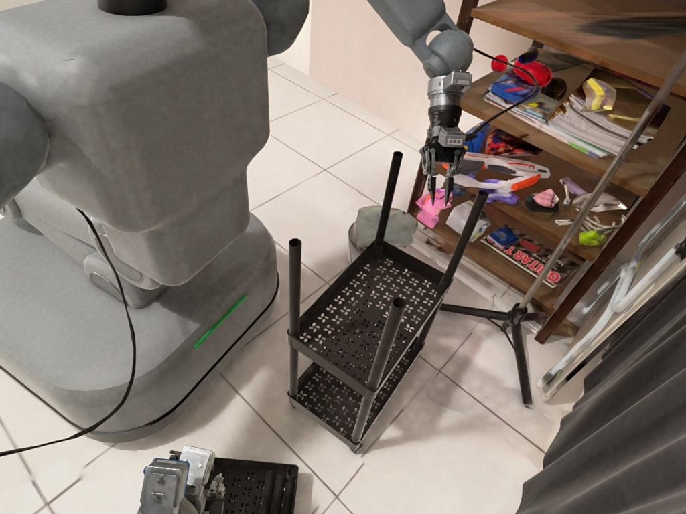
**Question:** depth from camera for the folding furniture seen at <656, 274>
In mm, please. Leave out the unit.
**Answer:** 764

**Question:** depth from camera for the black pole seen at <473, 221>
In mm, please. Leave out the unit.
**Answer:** 768

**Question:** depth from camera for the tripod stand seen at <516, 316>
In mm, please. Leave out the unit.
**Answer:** 1114

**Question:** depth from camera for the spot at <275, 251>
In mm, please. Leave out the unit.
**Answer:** 1041

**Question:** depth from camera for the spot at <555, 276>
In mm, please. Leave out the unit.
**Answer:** 1145

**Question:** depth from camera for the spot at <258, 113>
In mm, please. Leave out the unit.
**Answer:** 614

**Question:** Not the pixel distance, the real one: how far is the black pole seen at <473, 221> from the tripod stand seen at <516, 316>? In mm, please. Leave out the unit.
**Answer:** 464

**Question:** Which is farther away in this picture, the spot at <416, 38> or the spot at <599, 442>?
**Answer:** spot at <416, 38>

